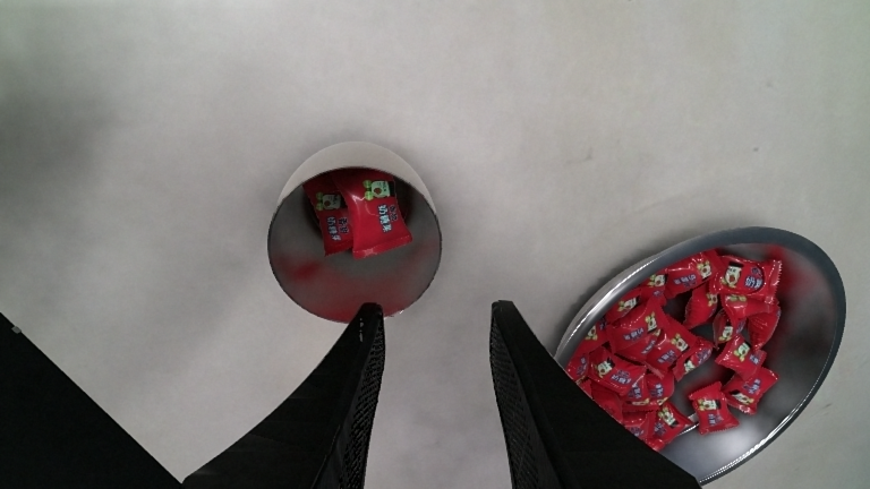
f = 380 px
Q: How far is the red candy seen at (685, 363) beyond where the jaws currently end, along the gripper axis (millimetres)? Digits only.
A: 109
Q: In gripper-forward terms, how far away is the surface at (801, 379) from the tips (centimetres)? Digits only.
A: 10.8
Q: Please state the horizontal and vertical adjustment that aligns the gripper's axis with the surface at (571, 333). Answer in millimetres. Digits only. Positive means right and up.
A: (81, -78)
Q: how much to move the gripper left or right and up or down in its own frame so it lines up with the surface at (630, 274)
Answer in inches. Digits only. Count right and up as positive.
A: (4.4, -1.7)
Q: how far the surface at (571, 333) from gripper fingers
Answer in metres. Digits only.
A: 0.137
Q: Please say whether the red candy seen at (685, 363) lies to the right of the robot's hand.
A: Yep
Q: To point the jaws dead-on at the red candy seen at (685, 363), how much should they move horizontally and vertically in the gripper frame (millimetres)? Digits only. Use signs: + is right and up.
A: (189, -140)
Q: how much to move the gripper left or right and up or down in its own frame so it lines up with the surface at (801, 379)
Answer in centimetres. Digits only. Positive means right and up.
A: (28.4, -15.6)
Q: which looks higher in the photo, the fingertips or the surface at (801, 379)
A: The fingertips
